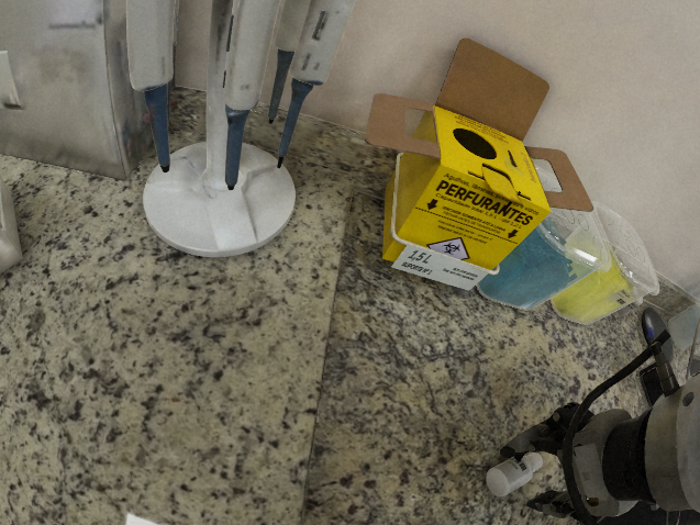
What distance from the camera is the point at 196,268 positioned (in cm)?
28.4

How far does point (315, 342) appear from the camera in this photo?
281 mm

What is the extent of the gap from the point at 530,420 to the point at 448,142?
0.31m

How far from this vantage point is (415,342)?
1.106 ft

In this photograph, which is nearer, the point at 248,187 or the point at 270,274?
the point at 270,274

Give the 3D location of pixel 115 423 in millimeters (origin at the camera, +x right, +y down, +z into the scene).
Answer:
(-177, 120, 192)

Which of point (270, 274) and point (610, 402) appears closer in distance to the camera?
point (270, 274)

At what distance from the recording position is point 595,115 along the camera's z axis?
0.30 meters

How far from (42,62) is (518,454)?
0.55 meters

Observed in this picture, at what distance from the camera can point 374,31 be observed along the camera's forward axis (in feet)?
0.93

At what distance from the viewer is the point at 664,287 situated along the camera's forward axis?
0.50m

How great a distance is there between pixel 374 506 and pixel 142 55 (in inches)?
14.36

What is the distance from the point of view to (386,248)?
1.124ft

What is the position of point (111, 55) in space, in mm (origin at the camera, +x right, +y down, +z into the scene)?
(-204, -177, 200)

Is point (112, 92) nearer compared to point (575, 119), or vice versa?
point (112, 92)

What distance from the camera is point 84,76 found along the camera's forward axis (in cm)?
20.5

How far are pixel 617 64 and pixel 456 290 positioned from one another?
0.34 metres
